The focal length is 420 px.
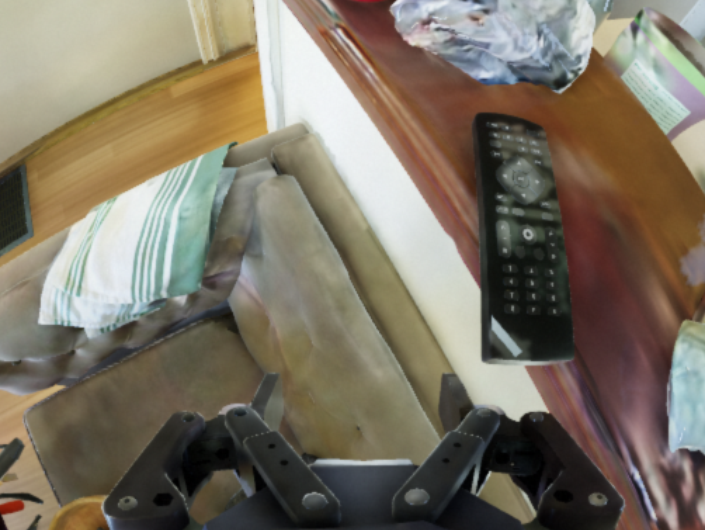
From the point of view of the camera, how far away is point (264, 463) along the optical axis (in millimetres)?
105

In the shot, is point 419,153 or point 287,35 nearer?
point 419,153

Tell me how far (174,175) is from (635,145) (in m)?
0.637

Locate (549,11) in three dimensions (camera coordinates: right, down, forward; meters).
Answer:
(0.148, -0.192, 0.251)

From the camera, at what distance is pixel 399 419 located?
53.1cm

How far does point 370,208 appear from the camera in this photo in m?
0.640

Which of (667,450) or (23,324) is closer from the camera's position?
(667,450)

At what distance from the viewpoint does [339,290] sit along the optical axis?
581 millimetres

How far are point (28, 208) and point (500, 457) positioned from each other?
1.846m

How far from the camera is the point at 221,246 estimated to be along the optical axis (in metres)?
0.676

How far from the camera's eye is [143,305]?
24.85 inches

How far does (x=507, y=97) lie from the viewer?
292 millimetres

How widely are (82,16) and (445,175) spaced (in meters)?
1.497

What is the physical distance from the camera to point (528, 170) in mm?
244

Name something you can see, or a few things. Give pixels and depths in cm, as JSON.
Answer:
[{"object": "black remote", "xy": [538, 281], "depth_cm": 21.7}, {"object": "green striped dish towel", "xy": [103, 255], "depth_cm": 56.0}]

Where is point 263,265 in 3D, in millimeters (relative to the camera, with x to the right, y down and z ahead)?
(-147, 0, 679)

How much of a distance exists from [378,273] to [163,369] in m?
0.488

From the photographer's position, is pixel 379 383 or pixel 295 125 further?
pixel 295 125
